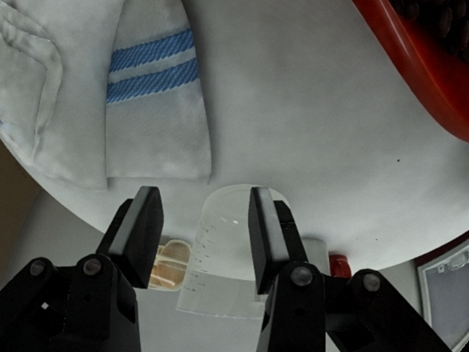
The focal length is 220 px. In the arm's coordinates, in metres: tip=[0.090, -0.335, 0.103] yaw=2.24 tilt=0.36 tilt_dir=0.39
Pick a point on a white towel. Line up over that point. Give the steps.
White towel: at (103, 100)
Going straight down, the gripper lands at: (216, 136)
Gap right in the image ~ -0.059 m
Gap up in the image ~ 0.026 m
Image right, in the arm's axes = (cos(yaw), sin(yaw)) = (cos(2.24), sin(2.24)) = (-0.620, 0.784)
Image up, in the arm's axes = (-sin(yaw), cos(yaw)) = (-0.784, -0.620)
Move = gap right * image right + gap up * image up = -0.059 * (-0.620, 0.784) + 0.026 * (-0.784, -0.620) = (0.016, -0.062) m
New position = tip + move = (0.090, -0.335) + (0.016, -0.062) = (0.106, -0.397) m
Length of the move = sqrt(0.016**2 + (-0.062)**2) = 0.064 m
Lined up to begin with (within 0.02 m)? 0.064 >= 0.02, so no
